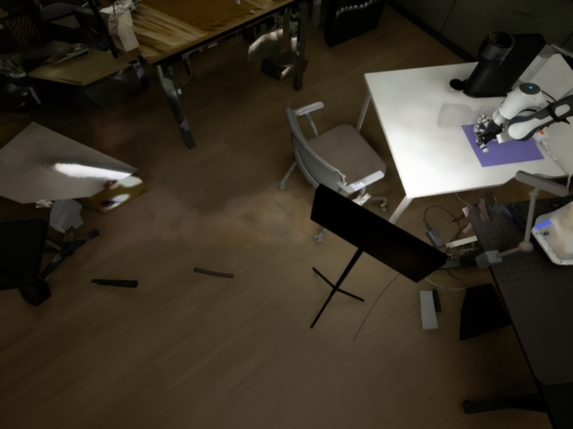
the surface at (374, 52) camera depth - 9.9 ft
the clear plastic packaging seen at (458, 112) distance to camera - 5.6 ft
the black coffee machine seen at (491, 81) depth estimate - 5.6 ft
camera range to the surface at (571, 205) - 4.0 ft
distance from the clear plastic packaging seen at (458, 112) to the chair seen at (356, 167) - 1.9 ft
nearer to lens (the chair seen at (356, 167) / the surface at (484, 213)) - the surface at (484, 213)
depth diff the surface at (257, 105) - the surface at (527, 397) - 3.4 ft
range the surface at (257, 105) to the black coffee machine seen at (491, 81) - 5.4 ft
